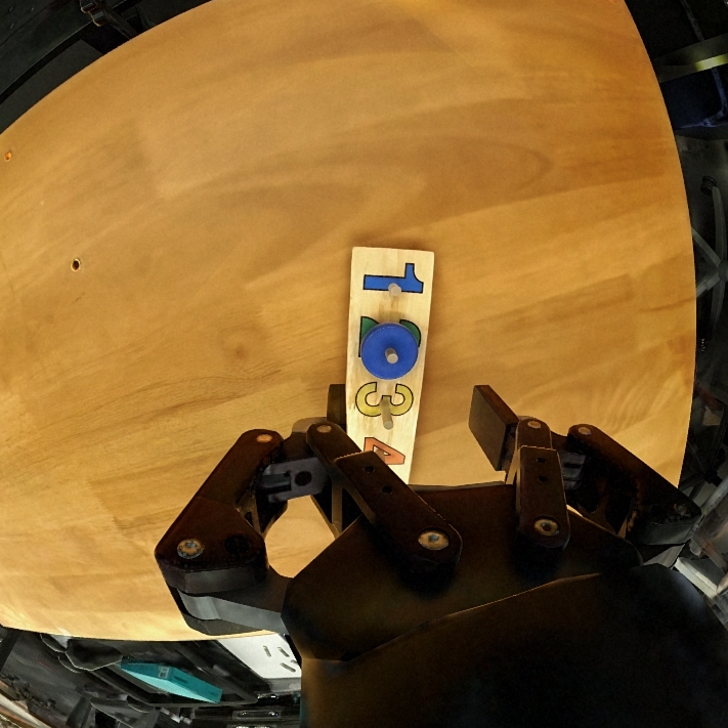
Tell me how far into the scene the blue disk at [409, 347] sits, measured from the camera. Answer in mm. Number only. Answer: 250
Tell me how far into the scene point [591, 396] sits, measured from the camera. Answer in mm. Number only. Answer: 301
Tell me how far into the scene point [347, 400] sits, measured from the camera. Answer in mm. Number only. Answer: 270
Tell me how far into the scene point [332, 5] sits, measured from the camera. Answer in mm. Number only. Answer: 186
Tell me how far into the scene point [485, 183] sits, measured from the camera. Answer in mm. Number only. Answer: 239
Tell me how far into the scene point [390, 568] sits, measured from the camera. Answer in mm. Number only. Answer: 69
What's the camera depth reading for point [88, 484] (mm)? Number only. Answer: 293
Let me know whether point [318, 317] is farther from the camera than 200 mm. Yes or no? Answer: Yes.
